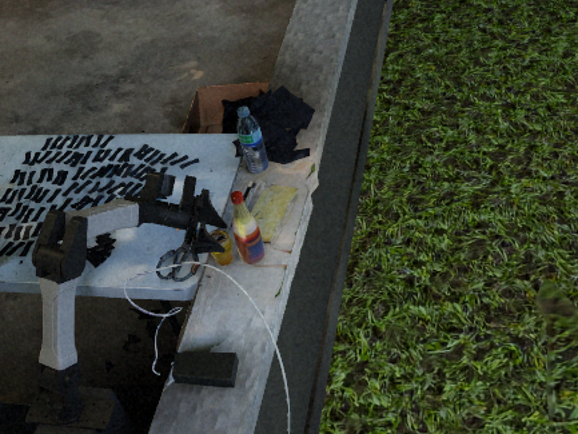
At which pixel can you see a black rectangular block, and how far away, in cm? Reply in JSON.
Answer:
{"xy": [190, 369], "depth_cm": 168.8}

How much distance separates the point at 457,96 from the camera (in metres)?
3.50

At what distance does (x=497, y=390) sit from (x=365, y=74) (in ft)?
4.88

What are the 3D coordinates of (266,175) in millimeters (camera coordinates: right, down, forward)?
(-63, -115, 2159)

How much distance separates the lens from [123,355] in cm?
256.6

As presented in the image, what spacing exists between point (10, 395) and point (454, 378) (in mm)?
1426

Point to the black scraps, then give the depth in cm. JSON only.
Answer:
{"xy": [275, 111], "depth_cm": 232.7}

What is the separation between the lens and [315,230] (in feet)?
7.91

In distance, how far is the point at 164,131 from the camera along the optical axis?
133.81 inches

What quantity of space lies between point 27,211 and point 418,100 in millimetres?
1926

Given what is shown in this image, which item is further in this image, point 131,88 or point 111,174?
point 131,88

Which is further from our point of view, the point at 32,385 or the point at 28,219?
the point at 32,385

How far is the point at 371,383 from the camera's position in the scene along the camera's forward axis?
8.255 ft

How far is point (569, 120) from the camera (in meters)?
3.26

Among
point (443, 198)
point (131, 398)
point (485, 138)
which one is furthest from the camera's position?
point (485, 138)

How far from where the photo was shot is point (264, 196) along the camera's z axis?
6.842 feet

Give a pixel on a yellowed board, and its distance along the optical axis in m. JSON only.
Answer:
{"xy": [270, 214], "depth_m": 2.034}

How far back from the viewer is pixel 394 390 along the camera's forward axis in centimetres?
248.5

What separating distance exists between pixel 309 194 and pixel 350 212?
2.876 ft

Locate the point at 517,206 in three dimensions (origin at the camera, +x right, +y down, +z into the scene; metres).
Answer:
(0.861, -0.041, 2.962)
